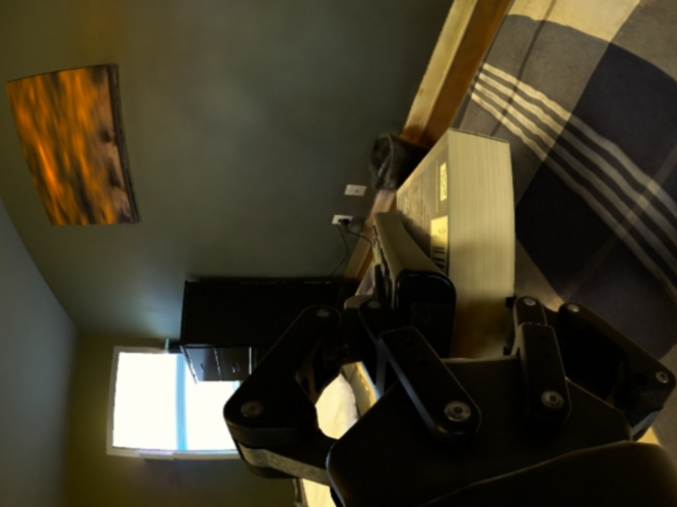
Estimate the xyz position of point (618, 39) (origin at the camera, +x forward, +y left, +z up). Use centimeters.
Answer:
(12.4, -17.6, 13.9)

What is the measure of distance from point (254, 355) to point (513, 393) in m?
1.986

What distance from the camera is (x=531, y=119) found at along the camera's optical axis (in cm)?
21.1

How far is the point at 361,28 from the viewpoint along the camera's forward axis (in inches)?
45.33

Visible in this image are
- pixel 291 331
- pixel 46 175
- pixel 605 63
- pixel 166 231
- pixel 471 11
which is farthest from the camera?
pixel 166 231

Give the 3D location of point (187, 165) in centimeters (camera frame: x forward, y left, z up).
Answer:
(148.3, 75.1, 43.4)

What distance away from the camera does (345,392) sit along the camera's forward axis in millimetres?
511

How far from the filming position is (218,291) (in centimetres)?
197.4

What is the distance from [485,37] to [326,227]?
4.513ft

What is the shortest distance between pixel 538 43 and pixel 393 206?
66.85 inches

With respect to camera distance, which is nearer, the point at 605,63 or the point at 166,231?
the point at 605,63

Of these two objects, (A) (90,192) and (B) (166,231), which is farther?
(B) (166,231)

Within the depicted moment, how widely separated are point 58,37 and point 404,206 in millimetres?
1608

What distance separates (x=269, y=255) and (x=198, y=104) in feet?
3.532

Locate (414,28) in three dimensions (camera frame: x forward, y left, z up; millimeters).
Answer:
(1174, -318, 975)

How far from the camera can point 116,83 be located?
1.065 meters

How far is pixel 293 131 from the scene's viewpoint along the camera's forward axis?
1476mm

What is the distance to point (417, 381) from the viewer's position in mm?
75

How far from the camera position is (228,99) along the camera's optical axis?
1285 millimetres

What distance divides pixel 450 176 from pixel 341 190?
5.631 ft

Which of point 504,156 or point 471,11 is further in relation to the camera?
point 471,11

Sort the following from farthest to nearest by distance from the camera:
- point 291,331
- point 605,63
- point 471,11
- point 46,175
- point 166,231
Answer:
point 166,231, point 46,175, point 471,11, point 605,63, point 291,331

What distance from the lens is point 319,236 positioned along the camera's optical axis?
6.753 ft
